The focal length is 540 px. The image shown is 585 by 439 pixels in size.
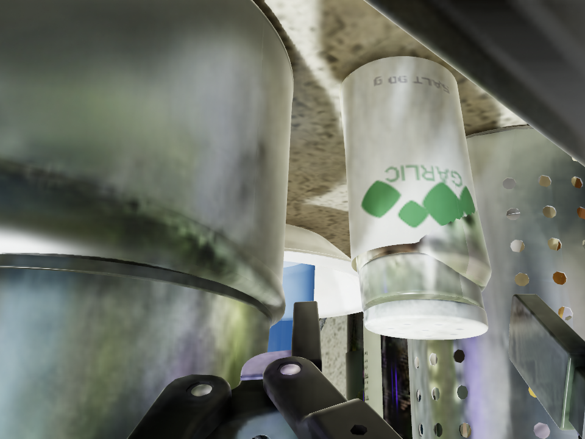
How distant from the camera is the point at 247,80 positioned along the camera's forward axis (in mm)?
170

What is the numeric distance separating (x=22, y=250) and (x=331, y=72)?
0.134 meters

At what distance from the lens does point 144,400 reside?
13.5cm

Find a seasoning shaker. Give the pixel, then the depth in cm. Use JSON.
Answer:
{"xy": [390, 178], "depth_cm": 18.0}

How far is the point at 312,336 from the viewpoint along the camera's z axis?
0.448 ft

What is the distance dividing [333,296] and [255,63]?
12.78 inches

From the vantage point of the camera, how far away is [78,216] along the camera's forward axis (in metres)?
0.134

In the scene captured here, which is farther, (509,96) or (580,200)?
(580,200)

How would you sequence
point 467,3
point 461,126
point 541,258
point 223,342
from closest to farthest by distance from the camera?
point 467,3, point 223,342, point 461,126, point 541,258

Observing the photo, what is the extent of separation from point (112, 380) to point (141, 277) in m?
0.025

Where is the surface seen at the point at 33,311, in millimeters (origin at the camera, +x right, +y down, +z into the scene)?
(-61, 22, 130)

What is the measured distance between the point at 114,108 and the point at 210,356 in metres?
0.071

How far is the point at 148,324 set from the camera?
0.140m

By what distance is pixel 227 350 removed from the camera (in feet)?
0.514

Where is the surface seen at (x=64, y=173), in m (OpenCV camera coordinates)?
(-0.056, -0.011, 0.135)

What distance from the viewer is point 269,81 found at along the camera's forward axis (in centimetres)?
18.1

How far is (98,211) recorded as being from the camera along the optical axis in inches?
5.36

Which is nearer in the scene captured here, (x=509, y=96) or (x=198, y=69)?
(x=509, y=96)
